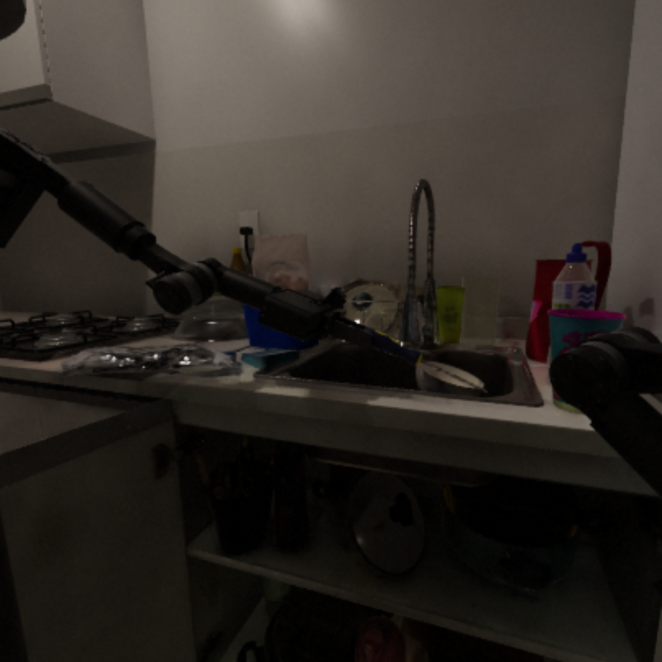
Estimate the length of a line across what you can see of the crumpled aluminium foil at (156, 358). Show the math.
Physical size ≈ 32.5 cm
Edges: (61, 362), (231, 356)
Apparent size = sqrt((231 - 61)^2 + (362 - 356)^2) = 170 px
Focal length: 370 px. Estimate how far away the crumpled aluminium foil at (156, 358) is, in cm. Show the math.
Depth = focal length * physical size / apparent size = 370 * 32.5 / 170 = 70.7 cm
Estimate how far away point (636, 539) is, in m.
0.53
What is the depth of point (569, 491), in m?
0.70
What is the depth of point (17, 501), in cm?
47.1
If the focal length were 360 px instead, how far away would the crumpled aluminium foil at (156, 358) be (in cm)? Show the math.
Depth = focal length * physical size / apparent size = 360 * 32.5 / 170 = 68.8 cm
